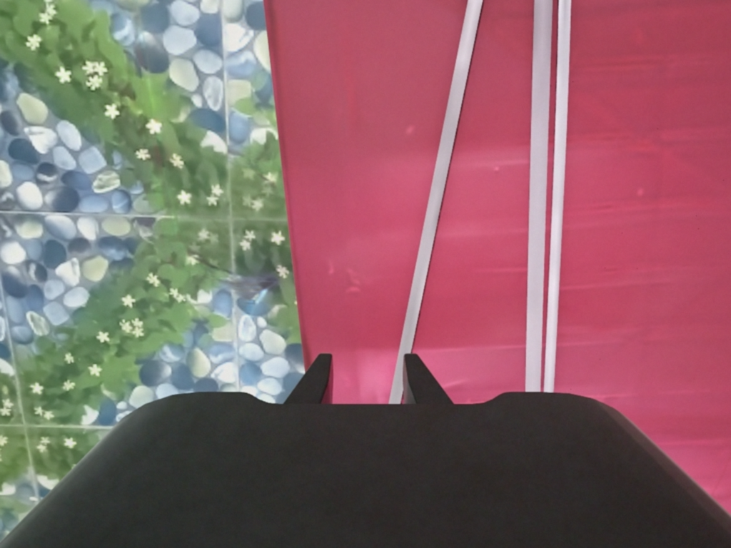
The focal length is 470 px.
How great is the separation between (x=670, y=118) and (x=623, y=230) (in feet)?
0.23

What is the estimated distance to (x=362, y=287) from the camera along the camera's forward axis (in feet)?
0.99

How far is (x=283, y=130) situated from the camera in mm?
279

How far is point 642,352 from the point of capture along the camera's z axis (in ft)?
1.03

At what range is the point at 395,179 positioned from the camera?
0.939 feet

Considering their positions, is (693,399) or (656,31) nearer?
(656,31)

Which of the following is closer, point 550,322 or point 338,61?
point 338,61

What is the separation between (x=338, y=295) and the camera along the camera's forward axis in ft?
1.00

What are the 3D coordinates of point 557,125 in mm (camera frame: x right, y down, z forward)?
(112, -86, 276)

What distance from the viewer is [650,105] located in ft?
0.91

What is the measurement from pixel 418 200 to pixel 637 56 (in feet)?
0.48

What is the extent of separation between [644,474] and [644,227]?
12.27 inches

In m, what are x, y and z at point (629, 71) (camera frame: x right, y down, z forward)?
(0.151, -0.116, 0.271)

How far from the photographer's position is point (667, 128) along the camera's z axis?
0.28m

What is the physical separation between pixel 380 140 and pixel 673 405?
26.8 cm

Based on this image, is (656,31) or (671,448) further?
(671,448)

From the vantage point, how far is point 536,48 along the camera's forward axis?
0.874ft
